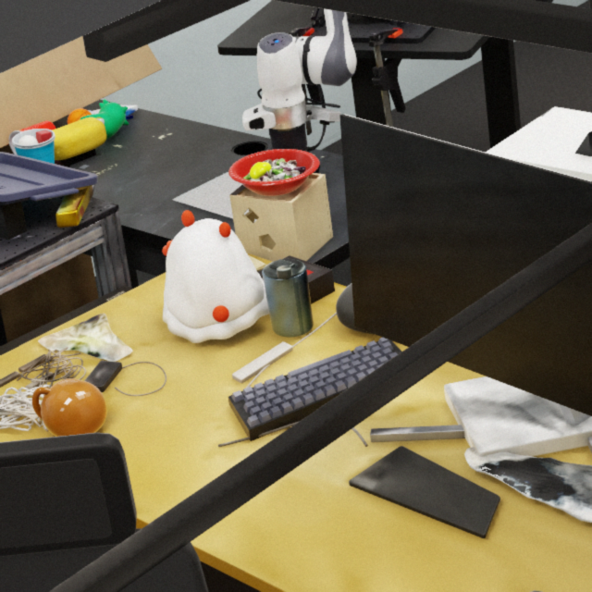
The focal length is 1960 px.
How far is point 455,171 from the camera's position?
295.8 centimetres

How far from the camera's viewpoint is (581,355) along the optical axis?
2.884 m

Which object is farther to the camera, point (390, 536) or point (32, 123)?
point (32, 123)

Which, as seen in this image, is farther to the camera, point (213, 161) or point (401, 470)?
point (213, 161)

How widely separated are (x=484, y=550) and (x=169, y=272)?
955 millimetres

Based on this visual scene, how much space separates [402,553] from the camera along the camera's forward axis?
9.373 ft

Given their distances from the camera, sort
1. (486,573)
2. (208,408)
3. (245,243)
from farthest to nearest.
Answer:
(245,243) > (208,408) > (486,573)

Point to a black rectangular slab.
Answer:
(467, 502)

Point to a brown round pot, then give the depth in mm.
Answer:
[76,398], 3235 mm

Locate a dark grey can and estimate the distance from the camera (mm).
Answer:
[293, 323], 3481 mm

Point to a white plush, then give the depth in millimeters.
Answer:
(203, 282), 3448 millimeters

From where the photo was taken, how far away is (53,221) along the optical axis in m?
3.941

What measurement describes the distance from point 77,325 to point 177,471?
584 mm

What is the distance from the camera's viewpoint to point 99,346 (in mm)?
3539

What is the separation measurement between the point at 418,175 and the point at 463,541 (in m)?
0.571

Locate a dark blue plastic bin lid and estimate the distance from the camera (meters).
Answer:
[38, 184], 3.991 meters

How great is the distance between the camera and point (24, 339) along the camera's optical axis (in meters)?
3.864

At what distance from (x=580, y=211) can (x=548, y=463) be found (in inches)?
16.34

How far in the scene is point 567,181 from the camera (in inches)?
109.91

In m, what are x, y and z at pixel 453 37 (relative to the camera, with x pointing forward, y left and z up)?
(4.319, -0.348, 0.570)

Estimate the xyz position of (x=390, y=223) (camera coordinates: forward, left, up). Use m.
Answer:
(3.108, -0.150, 0.115)

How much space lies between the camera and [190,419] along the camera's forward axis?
3.282m
